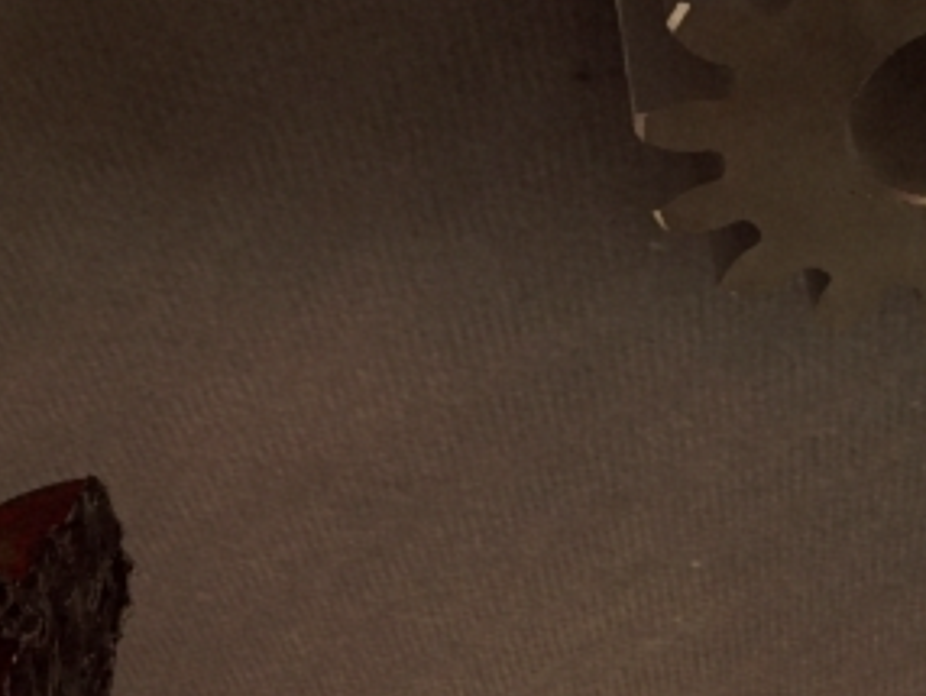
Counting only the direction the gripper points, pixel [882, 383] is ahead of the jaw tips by 0.057 metres.
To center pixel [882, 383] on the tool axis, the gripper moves 0.028 metres right and 0.020 metres down.
